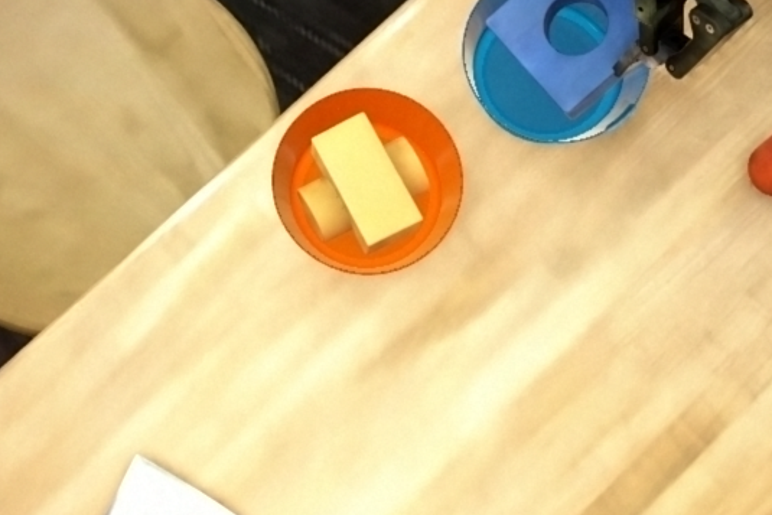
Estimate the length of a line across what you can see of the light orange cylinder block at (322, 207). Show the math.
Actual size ≈ 3.8 cm
Edge pixels: (310, 183), (337, 236)
Apparent size = √((337 - 310)² + (236 - 183)²) = 59 px
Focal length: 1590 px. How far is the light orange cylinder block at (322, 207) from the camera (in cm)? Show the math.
Depth = focal length · actual size / apparent size = 1590 · 3.8 / 59 = 102.4 cm
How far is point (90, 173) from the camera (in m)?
1.354
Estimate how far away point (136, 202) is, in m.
1.349
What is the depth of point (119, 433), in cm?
100.5
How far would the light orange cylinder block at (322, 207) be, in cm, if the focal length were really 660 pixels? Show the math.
Depth = focal length · actual size / apparent size = 660 · 3.8 / 59 = 42.5 cm
